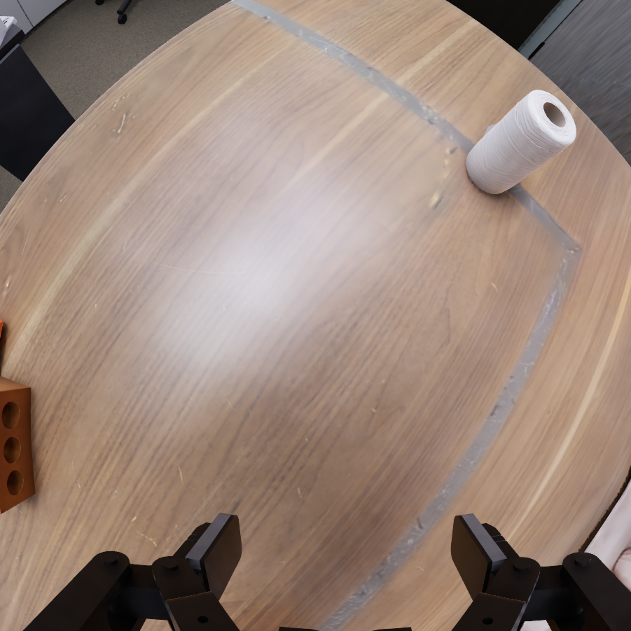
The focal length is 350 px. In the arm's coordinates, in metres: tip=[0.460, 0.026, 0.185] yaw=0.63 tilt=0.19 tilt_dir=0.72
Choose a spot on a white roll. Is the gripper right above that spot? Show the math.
White roll: pixel (527, 134)
Going straight down, the gripper lands at: (316, 452)
Gap right in the picture ≈ 0.135 m
Gap up in the picture ≈ 0.219 m
Picture right, in the arm's axes = (cos(yaw), sin(yaw)) = (cos(0.63), sin(0.63)) = (0.808, 0.589)
Picture up, in the arm's axes = (-sin(yaw), cos(yaw)) = (-0.589, 0.808)
Move = gap right × picture right + gap up × picture up = 0.135 × (0.808, 0.589) + 0.219 × (-0.589, 0.808) = (-0.020, 0.256) m
Goal = tip + move = (0.460, 0.026) + (-0.020, 0.256) = (0.440, 0.282) m
Length of the move = √((-0.020)² + 0.256²) = 0.257 m
Lined up (within 0.02 m)? 0.257 ≥ 0.02, so no
